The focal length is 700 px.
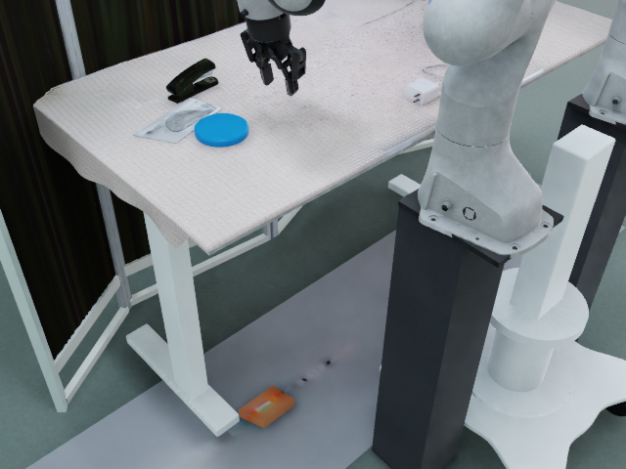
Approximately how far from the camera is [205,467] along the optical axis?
1.617 metres

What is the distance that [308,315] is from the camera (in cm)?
199.1

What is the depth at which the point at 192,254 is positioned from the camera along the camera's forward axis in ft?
7.180

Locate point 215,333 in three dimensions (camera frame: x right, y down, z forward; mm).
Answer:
(-270, 276, 1937)

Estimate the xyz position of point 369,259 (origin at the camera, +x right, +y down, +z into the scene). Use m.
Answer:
(0.174, 0.077, 2.175)

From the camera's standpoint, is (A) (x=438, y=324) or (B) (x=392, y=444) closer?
(A) (x=438, y=324)

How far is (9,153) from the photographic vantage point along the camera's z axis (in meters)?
1.366

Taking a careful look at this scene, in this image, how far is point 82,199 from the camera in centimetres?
166.3

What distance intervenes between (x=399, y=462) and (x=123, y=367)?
76.1cm

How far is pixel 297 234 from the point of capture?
2.266 m

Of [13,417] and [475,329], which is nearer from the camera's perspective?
[475,329]

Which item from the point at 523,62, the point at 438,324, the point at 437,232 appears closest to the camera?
the point at 523,62

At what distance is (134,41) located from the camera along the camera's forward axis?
1598mm

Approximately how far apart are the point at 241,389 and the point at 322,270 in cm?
50.1

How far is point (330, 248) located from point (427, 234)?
106.4 cm

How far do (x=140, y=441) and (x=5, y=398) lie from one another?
38.8 cm

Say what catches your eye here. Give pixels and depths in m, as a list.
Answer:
- white charger block (429, 90): 1.411 m
- orange block (276, 402): 1.727 m
- black stapler (180, 91): 1.404 m

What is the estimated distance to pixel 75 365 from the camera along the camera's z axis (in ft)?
6.049
